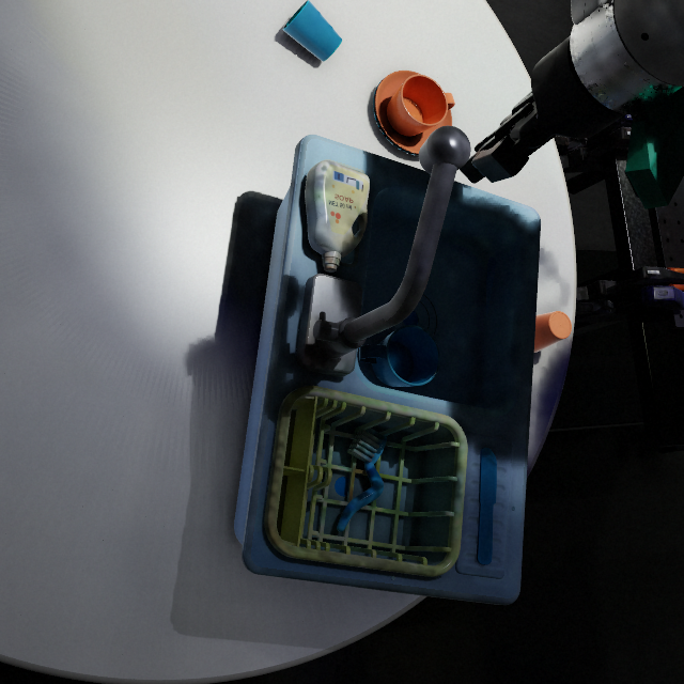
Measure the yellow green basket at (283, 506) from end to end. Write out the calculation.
True size ≈ 14.1 cm
Opposite edges: (357, 566), (380, 400)
Size in the image = √((380 − 357)² + (566 − 400)²) = 168 px
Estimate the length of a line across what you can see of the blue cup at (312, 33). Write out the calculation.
True size ≈ 3.6 cm
Opposite edges: (301, 45), (326, 20)
Size in the image = √((326 − 301)² + (45 − 20)²) = 35 px
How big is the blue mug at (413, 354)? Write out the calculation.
True size ≈ 6.5 cm
Opposite edges: (375, 374), (436, 343)
Size in the image = √((436 − 375)² + (374 − 343)²) = 68 px
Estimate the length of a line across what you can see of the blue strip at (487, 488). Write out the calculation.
True size ≈ 10.4 cm
Opposite edges: (485, 565), (489, 447)
Size in the image = √((489 − 485)² + (565 − 447)²) = 118 px
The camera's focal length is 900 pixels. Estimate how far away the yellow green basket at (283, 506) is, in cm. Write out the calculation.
Distance = focal length × true size ÷ size in the image = 900 × 14.1 ÷ 168 = 75.5 cm
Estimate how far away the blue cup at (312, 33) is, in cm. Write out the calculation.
Distance = focal length × true size ÷ size in the image = 900 × 3.6 ÷ 35 = 92.6 cm
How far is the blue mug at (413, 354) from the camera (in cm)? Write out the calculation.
Distance = focal length × true size ÷ size in the image = 900 × 6.5 ÷ 68 = 86.0 cm
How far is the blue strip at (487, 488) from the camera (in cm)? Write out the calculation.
Distance = focal length × true size ÷ size in the image = 900 × 10.4 ÷ 118 = 79.3 cm
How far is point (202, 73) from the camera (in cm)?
89.3
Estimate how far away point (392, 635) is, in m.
1.997
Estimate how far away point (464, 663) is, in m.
2.061
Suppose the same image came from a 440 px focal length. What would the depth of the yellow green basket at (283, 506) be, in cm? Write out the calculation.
Distance = focal length × true size ÷ size in the image = 440 × 14.1 ÷ 168 = 36.9 cm
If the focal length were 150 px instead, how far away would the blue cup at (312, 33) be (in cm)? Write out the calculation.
Distance = focal length × true size ÷ size in the image = 150 × 3.6 ÷ 35 = 15.4 cm
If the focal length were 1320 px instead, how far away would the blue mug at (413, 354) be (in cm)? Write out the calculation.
Distance = focal length × true size ÷ size in the image = 1320 × 6.5 ÷ 68 = 126.2 cm
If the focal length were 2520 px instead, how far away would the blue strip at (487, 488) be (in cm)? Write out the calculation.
Distance = focal length × true size ÷ size in the image = 2520 × 10.4 ÷ 118 = 222.1 cm
